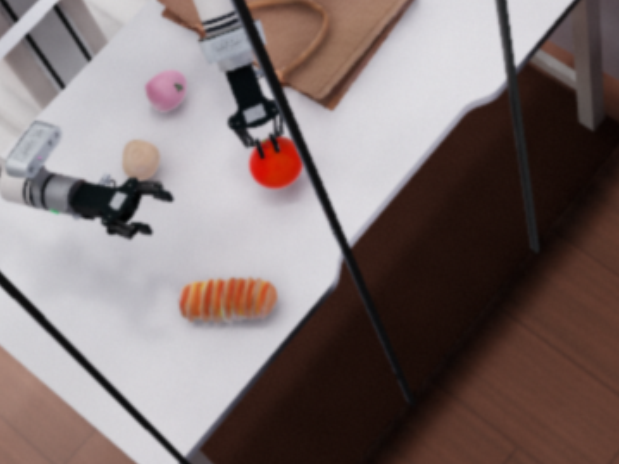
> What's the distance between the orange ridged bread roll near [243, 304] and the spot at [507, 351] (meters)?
0.87
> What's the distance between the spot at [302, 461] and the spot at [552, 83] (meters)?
0.96
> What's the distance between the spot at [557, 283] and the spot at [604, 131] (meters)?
0.35
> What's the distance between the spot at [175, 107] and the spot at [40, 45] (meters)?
0.47
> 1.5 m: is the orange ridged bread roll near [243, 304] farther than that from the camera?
Yep.
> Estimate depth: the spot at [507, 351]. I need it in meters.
3.08
